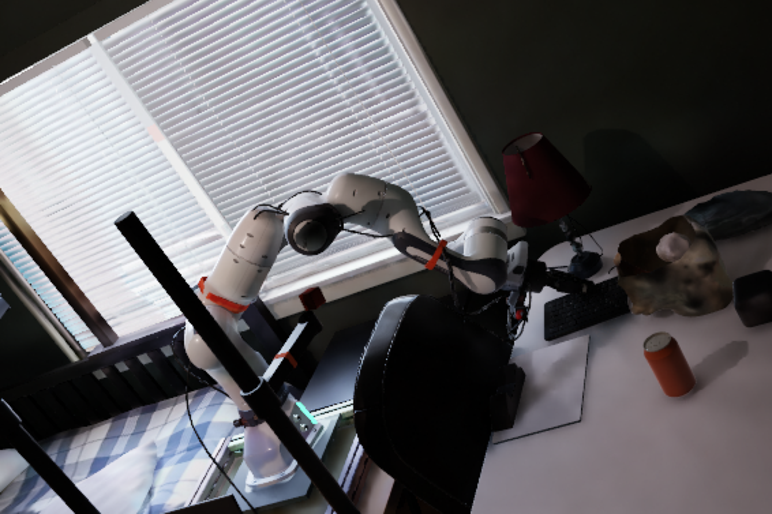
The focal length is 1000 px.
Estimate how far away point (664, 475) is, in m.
1.737
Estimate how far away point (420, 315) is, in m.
2.149
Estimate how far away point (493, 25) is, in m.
2.394
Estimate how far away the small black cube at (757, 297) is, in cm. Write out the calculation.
True size ≈ 10.2 cm
Edges: (751, 274), (764, 324)
Size in pixels = √((764 - 751)² + (324 - 274)²) = 52 px
Depth = focal length · true size / size in pixels = 1000 · 10.2 / 52 = 196.2 cm
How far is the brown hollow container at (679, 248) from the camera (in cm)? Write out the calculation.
True size ≈ 20.8 cm
Edges: (627, 294), (720, 253)
Size in pixels = √((720 - 627)² + (294 - 253)²) = 102 px
Depth = focal length · true size / size in pixels = 1000 · 20.8 / 102 = 203.9 cm
